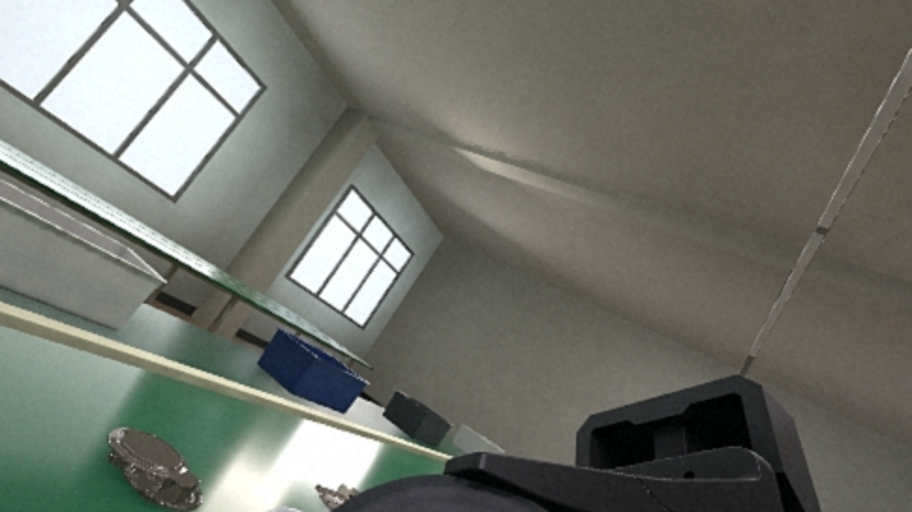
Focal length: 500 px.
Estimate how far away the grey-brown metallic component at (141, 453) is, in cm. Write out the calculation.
True size ≈ 10.8 cm
Endpoints: (110, 431), (194, 491)
Size in the image = √((194 - 110)² + (491 - 431)²) = 103 px
Depth = focal length × true size / size in the image = 500 × 10.8 / 103 = 52.4 cm
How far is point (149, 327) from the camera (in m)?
1.074
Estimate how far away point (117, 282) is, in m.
0.858
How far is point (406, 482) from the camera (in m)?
0.093
